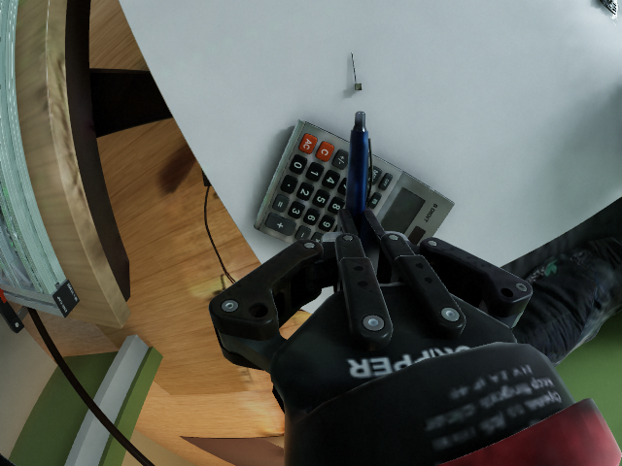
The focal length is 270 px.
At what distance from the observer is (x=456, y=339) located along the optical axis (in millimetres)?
72

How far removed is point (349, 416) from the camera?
0.039m

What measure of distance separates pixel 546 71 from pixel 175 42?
34.3 centimetres

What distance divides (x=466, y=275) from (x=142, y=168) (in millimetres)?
1163

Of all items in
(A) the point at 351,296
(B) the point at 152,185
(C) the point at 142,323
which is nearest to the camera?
(A) the point at 351,296

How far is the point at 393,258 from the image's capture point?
0.111m

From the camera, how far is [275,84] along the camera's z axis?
18.8 centimetres

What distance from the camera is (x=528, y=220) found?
0.242 metres

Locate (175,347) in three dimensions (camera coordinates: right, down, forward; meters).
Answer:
(-0.859, 0.723, 1.480)

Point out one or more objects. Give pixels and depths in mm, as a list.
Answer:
- blue pen (360,137): 140 mm

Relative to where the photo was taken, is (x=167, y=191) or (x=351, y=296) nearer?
(x=351, y=296)

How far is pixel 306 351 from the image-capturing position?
0.072 m

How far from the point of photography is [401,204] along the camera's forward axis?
0.214m

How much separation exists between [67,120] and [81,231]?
0.423 ft

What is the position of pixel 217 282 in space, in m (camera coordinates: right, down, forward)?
(-0.439, 0.234, 1.214)

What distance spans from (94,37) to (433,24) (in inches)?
49.93

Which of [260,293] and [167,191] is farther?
[167,191]

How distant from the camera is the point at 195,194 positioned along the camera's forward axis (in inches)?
39.56
